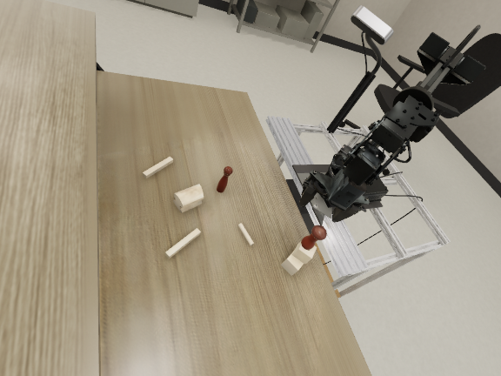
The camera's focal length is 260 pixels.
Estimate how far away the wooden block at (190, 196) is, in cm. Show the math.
Actual size ≈ 5.4 cm
Edges: (175, 204), (202, 192)
Size in pixels = √((202 - 175)² + (204 - 192)²) = 30 px
Distance from the camera = focal length × actual size / size in pixels = 260 × 5.4 / 30 = 46.8 cm
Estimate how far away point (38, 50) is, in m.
0.42
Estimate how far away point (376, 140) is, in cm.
31.9
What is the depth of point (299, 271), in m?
0.52
